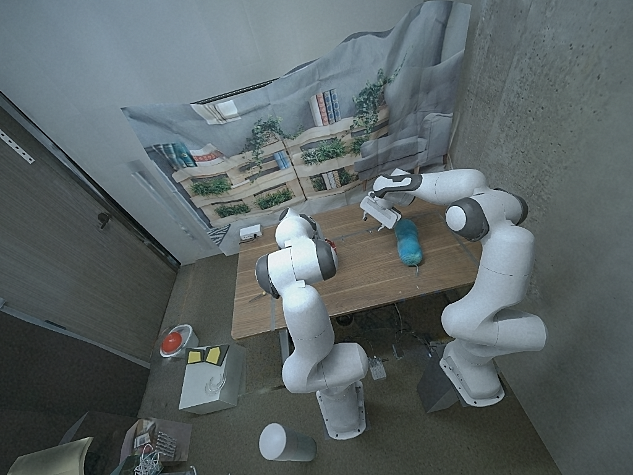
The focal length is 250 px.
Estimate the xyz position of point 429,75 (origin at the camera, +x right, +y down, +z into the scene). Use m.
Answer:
(0.544, -0.775, 1.182)

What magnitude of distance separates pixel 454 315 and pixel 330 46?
1.76 m

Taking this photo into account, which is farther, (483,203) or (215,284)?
(215,284)

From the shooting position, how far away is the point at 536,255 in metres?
1.12

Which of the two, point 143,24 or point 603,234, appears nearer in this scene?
point 603,234

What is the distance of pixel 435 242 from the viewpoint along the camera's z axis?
1342 millimetres

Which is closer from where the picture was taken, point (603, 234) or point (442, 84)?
point (603, 234)

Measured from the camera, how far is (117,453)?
4.582 ft

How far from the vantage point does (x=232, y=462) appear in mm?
1591

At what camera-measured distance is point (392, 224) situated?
1131mm

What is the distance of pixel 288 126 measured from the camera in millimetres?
1220

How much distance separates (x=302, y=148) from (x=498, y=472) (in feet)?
6.74

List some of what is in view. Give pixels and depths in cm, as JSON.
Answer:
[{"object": "white box", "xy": [212, 368], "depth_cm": 174.0}, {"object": "white bucket", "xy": [182, 333], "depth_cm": 216.1}]

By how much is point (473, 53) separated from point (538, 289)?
118.4 cm

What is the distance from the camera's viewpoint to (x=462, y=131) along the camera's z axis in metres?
1.44

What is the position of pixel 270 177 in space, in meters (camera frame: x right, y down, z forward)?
(-0.272, -0.352, 1.453)

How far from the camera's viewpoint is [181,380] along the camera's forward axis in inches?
78.68

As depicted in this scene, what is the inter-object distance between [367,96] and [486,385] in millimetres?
1252
